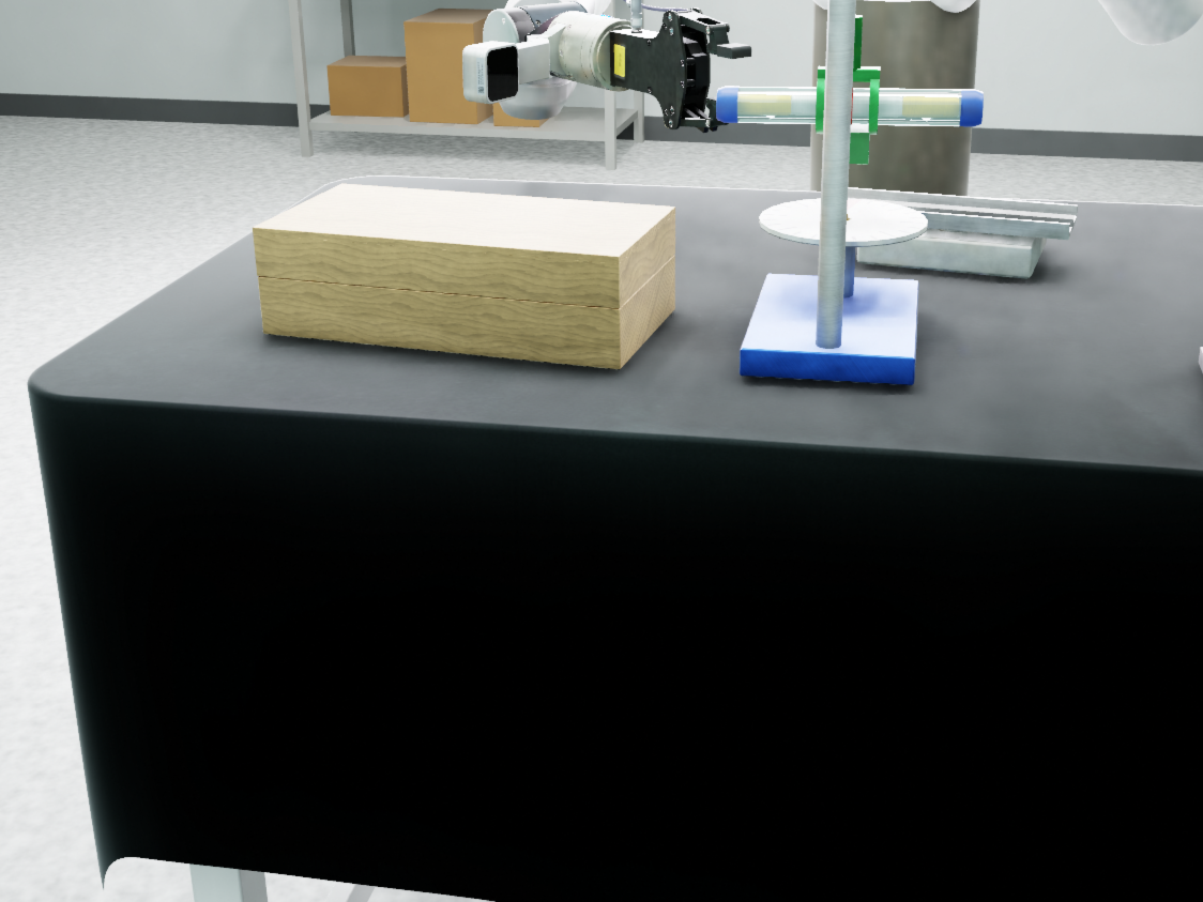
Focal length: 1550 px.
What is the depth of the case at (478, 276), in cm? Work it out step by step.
Physical size ~ 28.3 cm
Edge pixels: (255, 261), (675, 290)
Size in the image = sqrt((675 - 255)**2 + (290 - 261)**2) = 421 px
Distance from the camera = focal length * physical size / size in the image = 1550 * 28.3 / 421 = 104.2 cm
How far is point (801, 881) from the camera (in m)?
0.977
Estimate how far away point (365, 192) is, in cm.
111.9
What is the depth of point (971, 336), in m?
1.045
